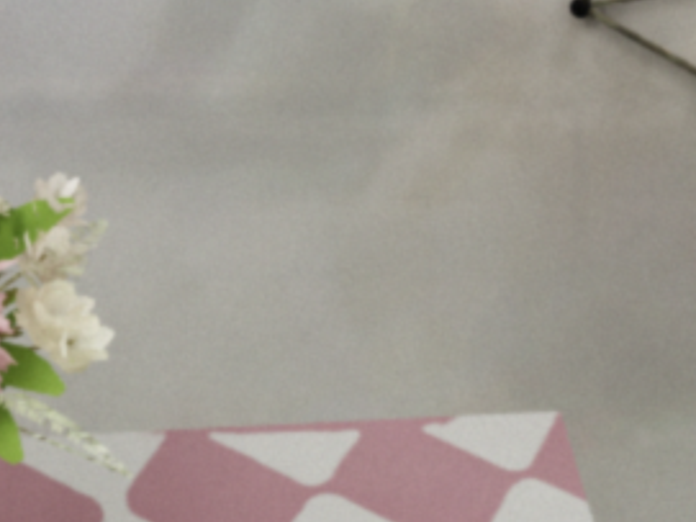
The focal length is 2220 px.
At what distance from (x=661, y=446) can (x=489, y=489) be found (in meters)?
1.091

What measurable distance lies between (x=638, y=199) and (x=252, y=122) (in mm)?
440

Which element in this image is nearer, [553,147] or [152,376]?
[152,376]

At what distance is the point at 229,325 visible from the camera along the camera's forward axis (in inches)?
91.21

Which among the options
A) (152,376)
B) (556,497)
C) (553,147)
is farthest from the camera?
(553,147)

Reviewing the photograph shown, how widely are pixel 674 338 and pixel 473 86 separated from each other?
419mm

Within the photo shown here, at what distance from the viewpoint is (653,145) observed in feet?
8.504

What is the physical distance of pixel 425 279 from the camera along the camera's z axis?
2.399 metres

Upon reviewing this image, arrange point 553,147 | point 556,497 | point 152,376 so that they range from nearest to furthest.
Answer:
point 556,497
point 152,376
point 553,147

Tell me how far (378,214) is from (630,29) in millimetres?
470

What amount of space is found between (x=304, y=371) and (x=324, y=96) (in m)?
0.421

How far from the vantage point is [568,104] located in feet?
8.604

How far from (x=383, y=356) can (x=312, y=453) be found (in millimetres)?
1097

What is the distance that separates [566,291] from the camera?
2413 millimetres

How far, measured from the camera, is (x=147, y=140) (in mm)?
2491

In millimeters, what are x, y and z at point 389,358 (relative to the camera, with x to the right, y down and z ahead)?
(42, 101, 2314)

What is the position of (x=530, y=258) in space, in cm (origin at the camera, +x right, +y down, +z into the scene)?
(19.7, -0.3, 244.1)

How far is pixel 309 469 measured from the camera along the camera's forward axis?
1212mm

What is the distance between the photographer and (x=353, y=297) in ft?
7.767

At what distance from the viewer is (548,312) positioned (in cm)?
238.9

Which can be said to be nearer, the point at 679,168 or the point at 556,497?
the point at 556,497

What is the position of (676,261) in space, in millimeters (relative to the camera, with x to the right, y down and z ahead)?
(357, 0, 2467)
